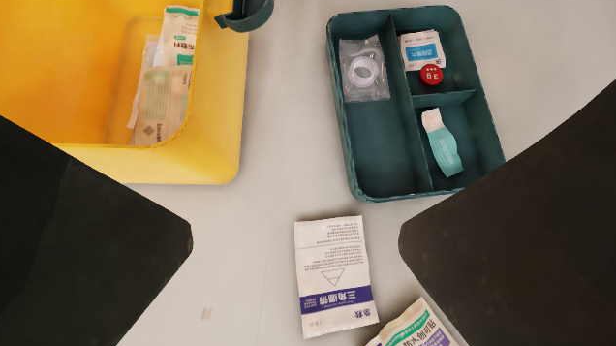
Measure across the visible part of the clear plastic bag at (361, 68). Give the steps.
Actual size ≈ 5.1 cm
Opposite edges: (341, 71), (385, 66)
Size in the image = √((385 - 341)² + (71 - 66)²) = 44 px
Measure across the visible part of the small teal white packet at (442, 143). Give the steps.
Actual size ≈ 7.5 cm
Opposite edges: (430, 109), (454, 174)
Size in the image = √((454 - 430)² + (174 - 109)²) = 69 px
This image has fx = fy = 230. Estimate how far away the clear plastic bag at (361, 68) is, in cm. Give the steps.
Depth = focal length · actual size / size in the image = 230 · 5.1 / 44 = 26.7 cm
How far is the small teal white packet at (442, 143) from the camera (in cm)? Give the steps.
Depth = focal length · actual size / size in the image = 230 · 7.5 / 69 = 25.0 cm
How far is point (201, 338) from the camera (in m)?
0.216
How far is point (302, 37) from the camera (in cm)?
28.7
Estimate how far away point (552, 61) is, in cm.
29.0
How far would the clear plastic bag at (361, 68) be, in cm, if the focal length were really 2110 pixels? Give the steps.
Depth = focal length · actual size / size in the image = 2110 · 5.1 / 44 = 244.6 cm
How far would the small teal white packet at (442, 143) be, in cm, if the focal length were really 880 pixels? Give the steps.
Depth = focal length · actual size / size in the image = 880 · 7.5 / 69 = 95.7 cm
